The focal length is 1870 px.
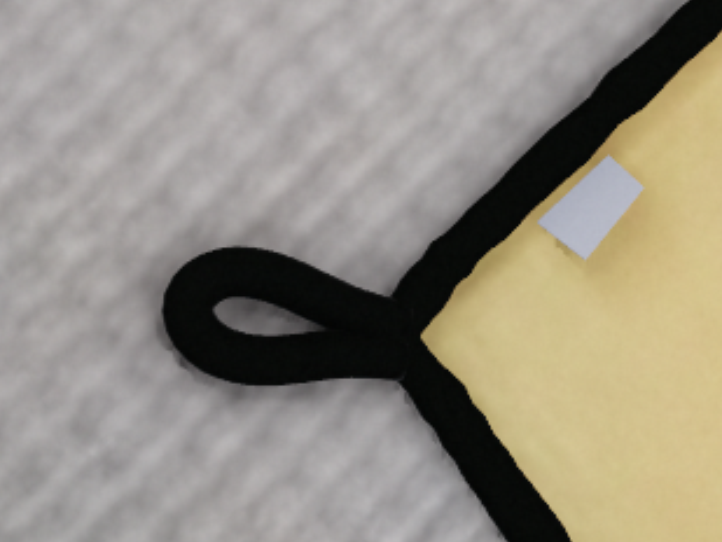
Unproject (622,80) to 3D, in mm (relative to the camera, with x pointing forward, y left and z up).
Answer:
(325, -44, 32)

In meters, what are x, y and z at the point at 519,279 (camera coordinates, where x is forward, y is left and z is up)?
(0.316, -0.026, -0.001)

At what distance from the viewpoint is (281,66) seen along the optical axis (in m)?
0.311

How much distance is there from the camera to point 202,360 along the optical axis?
29.2 centimetres

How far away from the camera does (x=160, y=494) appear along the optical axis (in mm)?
295

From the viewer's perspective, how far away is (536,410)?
0.315 m

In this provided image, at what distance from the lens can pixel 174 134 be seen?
30.3cm

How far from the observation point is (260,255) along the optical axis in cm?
29.7

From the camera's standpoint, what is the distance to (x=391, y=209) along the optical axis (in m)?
0.315

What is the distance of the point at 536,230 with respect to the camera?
0.319 meters

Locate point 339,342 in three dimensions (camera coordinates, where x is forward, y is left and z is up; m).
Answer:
(0.301, 0.003, -0.011)

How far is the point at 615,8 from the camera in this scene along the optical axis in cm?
33.4
